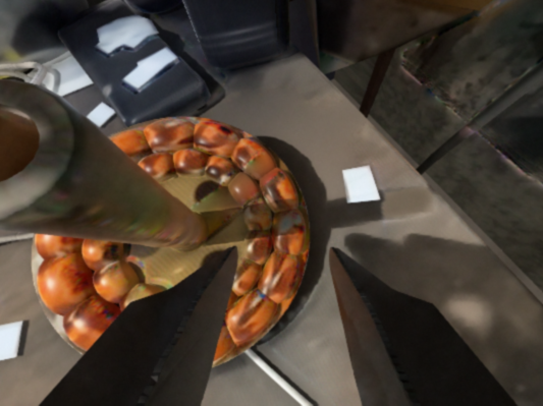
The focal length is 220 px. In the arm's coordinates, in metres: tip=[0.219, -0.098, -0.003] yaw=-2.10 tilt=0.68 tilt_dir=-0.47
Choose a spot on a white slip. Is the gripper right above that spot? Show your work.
White slip: pixel (364, 189)
Where the gripper would land: (287, 263)
Gap right in the picture ≈ 0.050 m
Gap up in the picture ≈ 0.050 m
Picture right, in the arm's axes = (cos(yaw), sin(yaw)) = (cos(-2.10), sin(-2.10)) = (-0.505, -0.863)
Picture up, in the arm's axes = (-sin(yaw), cos(yaw)) = (0.863, -0.505)
Move = gap right · picture right + gap up · picture up = 0.050 · (-0.505, -0.863) + 0.050 · (0.863, -0.505) = (0.018, -0.068) m
New position = tip + move = (0.219, -0.098) + (0.018, -0.068) = (0.237, -0.166) m
Distance to move = √(0.018² + (-0.068)²) = 0.070 m
Lined up (within 0.02 m)? 0.070 ≥ 0.02, so no
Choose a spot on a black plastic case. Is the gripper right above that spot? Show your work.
Black plastic case: pixel (176, 95)
Where the gripper would land: (287, 263)
Gap right in the picture ≈ -0.082 m
Gap up in the picture ≈ 0.121 m
Picture right, in the arm's axes = (cos(yaw), sin(yaw)) = (cos(-2.10), sin(-2.10)) = (-0.505, -0.863)
Picture up, in the arm's axes = (-sin(yaw), cos(yaw)) = (0.863, -0.505)
Move = gap right · picture right + gap up · picture up = -0.082 · (-0.505, -0.863) + 0.121 · (0.863, -0.505) = (0.146, 0.010) m
New position = tip + move = (0.219, -0.098) + (0.146, 0.010) = (0.365, -0.088) m
Distance to move = √(0.146² + 0.010²) = 0.146 m
Lined up (within 0.02 m)? 0.146 ≥ 0.02, so no
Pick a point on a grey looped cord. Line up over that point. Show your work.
Grey looped cord: pixel (0, 71)
Where the gripper would land: (287, 263)
Gap right in the picture ≈ -0.243 m
Gap up in the picture ≈ 0.159 m
Picture right, in the arm's axes = (cos(yaw), sin(yaw)) = (cos(-2.10), sin(-2.10)) = (-0.505, -0.863)
Picture up, in the arm's axes = (-sin(yaw), cos(yaw)) = (0.863, -0.505)
Move = gap right · picture right + gap up · picture up = -0.243 · (-0.505, -0.863) + 0.159 · (0.863, -0.505) = (0.260, 0.129) m
New position = tip + move = (0.219, -0.098) + (0.260, 0.129) = (0.479, 0.031) m
Distance to move = √(0.260² + 0.129²) = 0.290 m
Already lined up (within 0.02 m)? 0.290 ≥ 0.02, so no
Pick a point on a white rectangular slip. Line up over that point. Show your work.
White rectangular slip: pixel (4, 338)
Where the gripper would land: (287, 263)
Gap right in the picture ≈ -0.161 m
Gap up in the picture ≈ -0.039 m
Picture right, in the arm's axes = (cos(yaw), sin(yaw)) = (cos(-2.10), sin(-2.10)) = (-0.505, -0.863)
Picture up, in the arm's axes = (-sin(yaw), cos(yaw)) = (0.863, -0.505)
Move = gap right · picture right + gap up · picture up = -0.161 · (-0.505, -0.863) + (-0.039) · (0.863, -0.505) = (0.048, 0.159) m
New position = tip + move = (0.219, -0.098) + (0.048, 0.159) = (0.267, 0.061) m
Distance to move = √(0.048² + 0.159²) = 0.166 m
Already lined up (within 0.02 m)? 0.166 ≥ 0.02, so no
